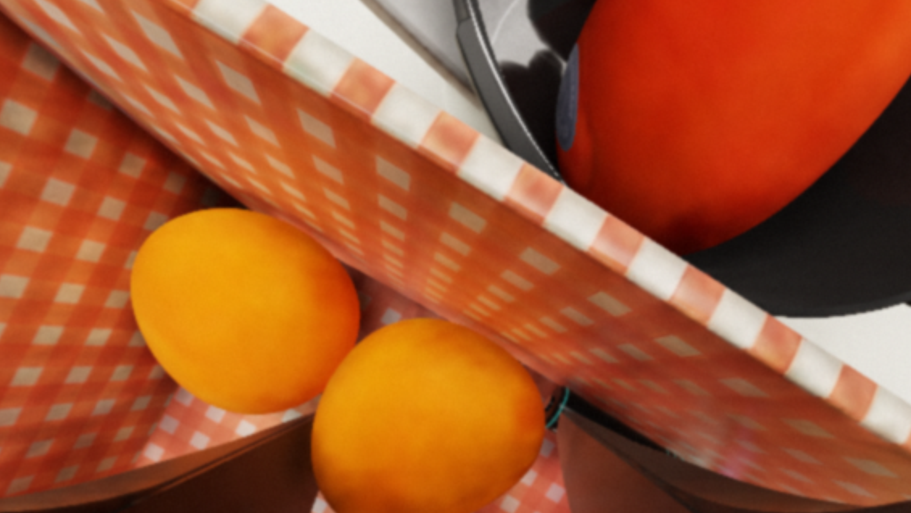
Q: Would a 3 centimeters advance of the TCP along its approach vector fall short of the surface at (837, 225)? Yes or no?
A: No
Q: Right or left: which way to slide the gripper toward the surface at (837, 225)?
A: right
